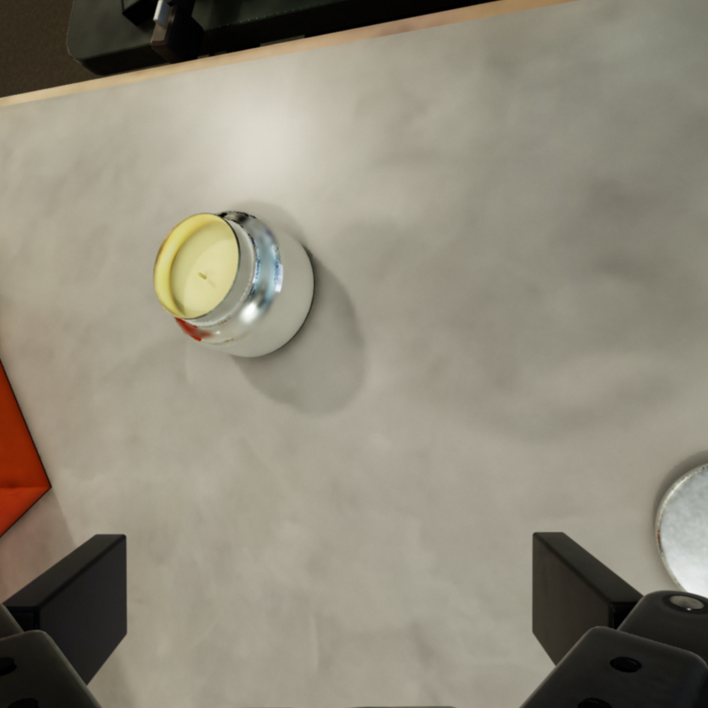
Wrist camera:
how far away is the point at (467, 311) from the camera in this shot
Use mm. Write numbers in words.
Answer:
three hundred four millimetres
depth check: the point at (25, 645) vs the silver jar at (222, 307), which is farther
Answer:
the silver jar at (222, 307)
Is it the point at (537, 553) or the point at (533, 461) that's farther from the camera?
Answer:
the point at (533, 461)
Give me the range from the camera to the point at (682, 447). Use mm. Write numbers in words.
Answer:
two hundred fifty-three millimetres
